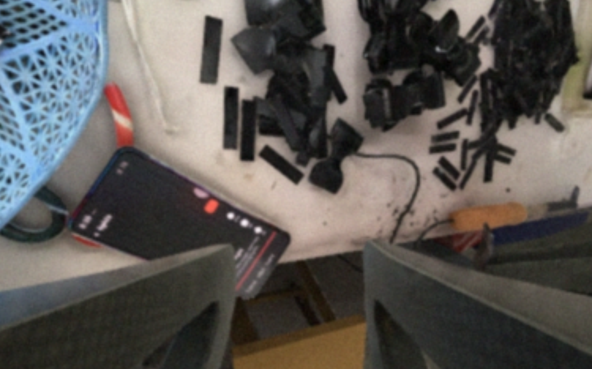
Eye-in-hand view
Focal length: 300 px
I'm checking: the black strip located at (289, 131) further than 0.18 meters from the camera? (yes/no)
yes

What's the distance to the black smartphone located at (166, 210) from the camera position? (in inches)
9.1 inches

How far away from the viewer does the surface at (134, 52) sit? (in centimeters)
21.7 centimeters

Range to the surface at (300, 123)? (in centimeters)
25.9 centimeters

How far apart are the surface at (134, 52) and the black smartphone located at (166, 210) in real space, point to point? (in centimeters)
11.4 centimeters

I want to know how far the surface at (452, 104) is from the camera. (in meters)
0.323 meters

